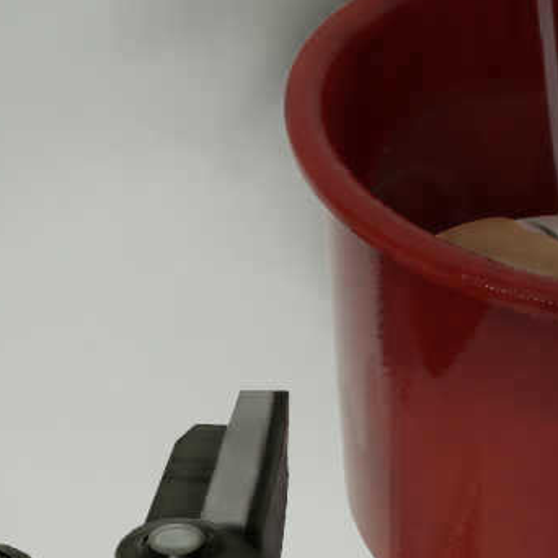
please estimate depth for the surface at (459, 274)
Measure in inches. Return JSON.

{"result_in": 4.9}

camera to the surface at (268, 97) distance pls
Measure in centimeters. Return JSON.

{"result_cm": 20.7}

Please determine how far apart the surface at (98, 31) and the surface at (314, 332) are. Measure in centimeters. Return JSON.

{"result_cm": 7.5}

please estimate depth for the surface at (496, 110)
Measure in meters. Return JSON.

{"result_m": 0.197}

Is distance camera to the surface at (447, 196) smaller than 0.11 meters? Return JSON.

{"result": false}

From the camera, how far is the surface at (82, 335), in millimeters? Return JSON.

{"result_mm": 244}

